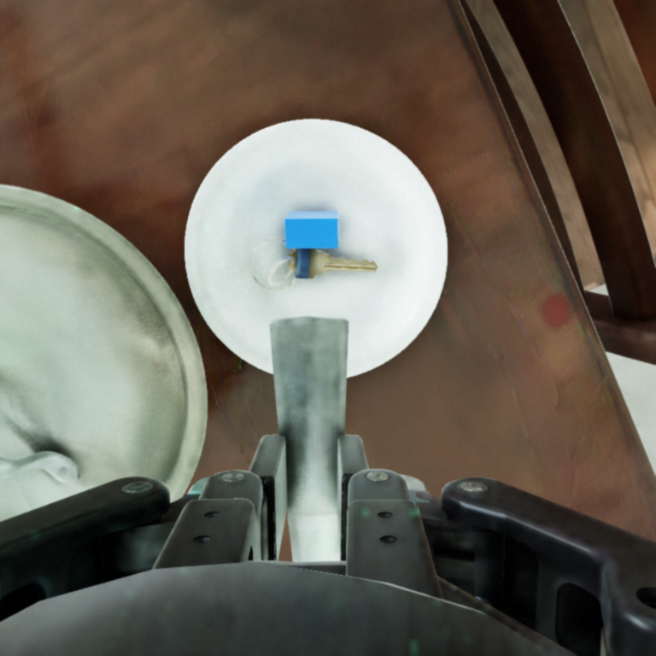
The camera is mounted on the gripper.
Figure out whether point (345, 331) or the blue toy brick at (321, 237) is nearer the camera.
1) the blue toy brick at (321, 237)
2) point (345, 331)
2
Can you estimate how far point (143, 521) is from the blue toy brick at (321, 237)?
1) 23.0cm
2) 48.8cm
3) 103.6cm
4) 220.0cm
1
I'd like the distance from the camera to the key at (303, 260).
1) 34.5cm
2) 24.3cm
1
